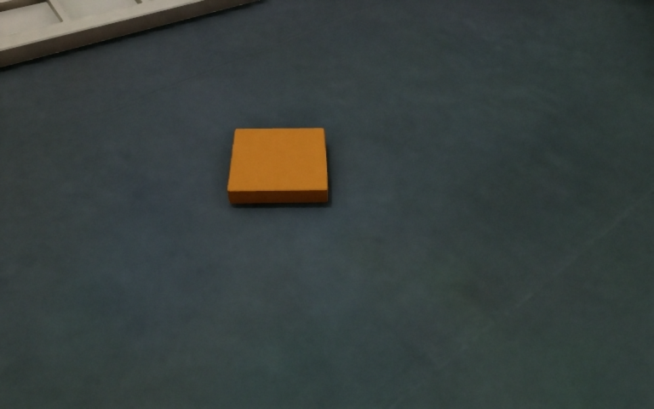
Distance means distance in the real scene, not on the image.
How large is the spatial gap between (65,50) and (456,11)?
0.153 meters

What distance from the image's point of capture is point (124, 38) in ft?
0.683

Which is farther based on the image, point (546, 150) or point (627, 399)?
point (546, 150)

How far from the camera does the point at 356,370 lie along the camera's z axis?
115mm

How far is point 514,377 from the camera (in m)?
0.114

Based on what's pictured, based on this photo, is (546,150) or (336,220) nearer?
(336,220)

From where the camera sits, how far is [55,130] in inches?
6.64

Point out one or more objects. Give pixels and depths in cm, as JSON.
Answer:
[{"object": "orange square tile", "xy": [257, 152], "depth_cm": 15.4}]

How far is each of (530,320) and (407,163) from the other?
5.8 centimetres

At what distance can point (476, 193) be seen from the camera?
0.501ft

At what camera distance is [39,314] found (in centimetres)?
12.3

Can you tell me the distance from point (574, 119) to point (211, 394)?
0.139 metres

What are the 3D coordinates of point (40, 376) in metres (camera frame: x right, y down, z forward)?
(-0.058, 0.035, 0.113)

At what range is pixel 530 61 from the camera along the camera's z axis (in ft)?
0.664

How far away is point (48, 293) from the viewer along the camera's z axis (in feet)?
0.416

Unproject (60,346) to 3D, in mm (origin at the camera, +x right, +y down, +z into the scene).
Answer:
(-56, 30, 117)

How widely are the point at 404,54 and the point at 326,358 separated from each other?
127 millimetres
